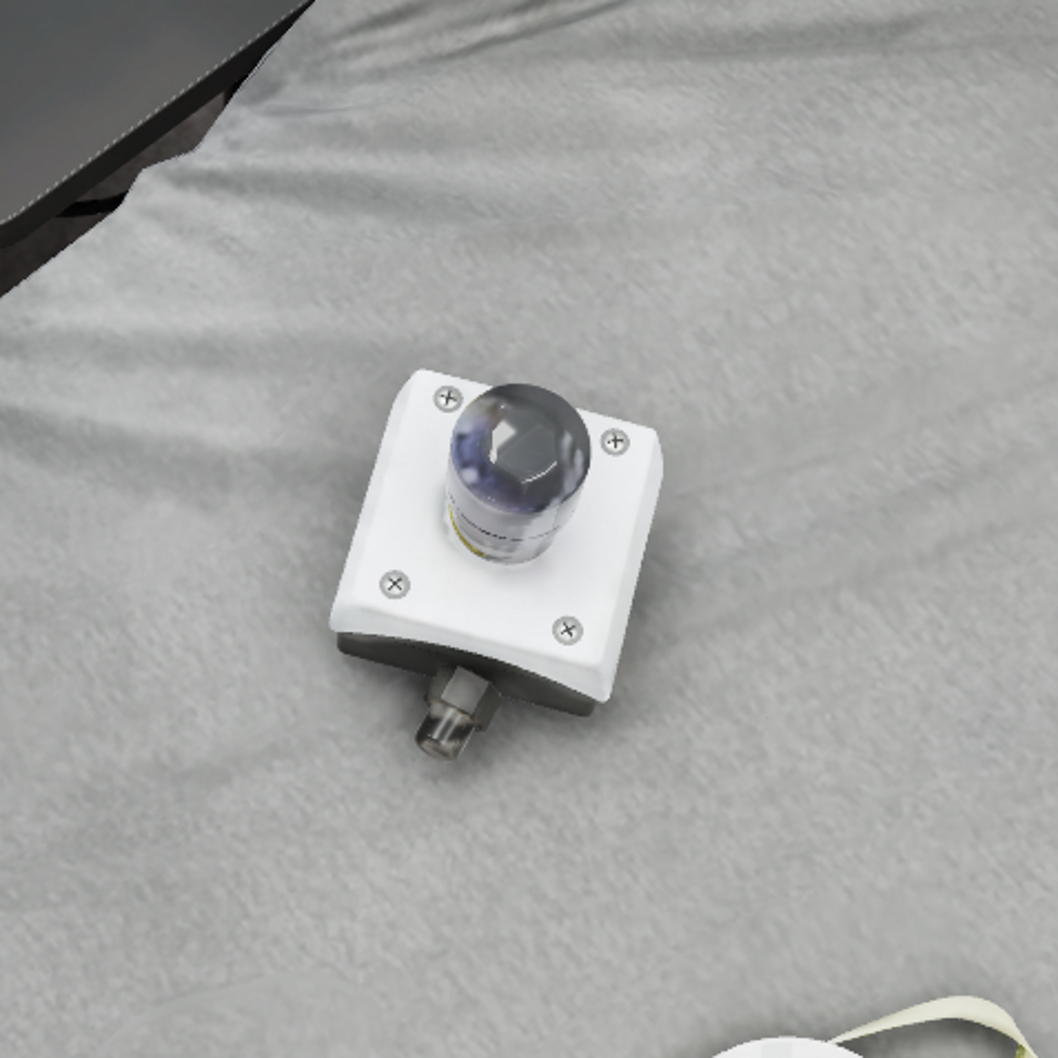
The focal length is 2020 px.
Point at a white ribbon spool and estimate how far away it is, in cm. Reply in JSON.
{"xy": [985, 1014], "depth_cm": 55.8}
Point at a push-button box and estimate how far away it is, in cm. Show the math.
Position in the image: (520, 500)
Endpoints: (352, 539), (629, 608)
Size in the image = √((629 − 352)² + (608 − 539)²) = 285 px
Actual size ≈ 7.8 cm
Depth = focal length × actual size ÷ size in the image = 2020 × 7.8 ÷ 285 = 55.3 cm
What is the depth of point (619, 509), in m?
0.557
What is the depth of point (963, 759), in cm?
59.3
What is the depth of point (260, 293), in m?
0.637
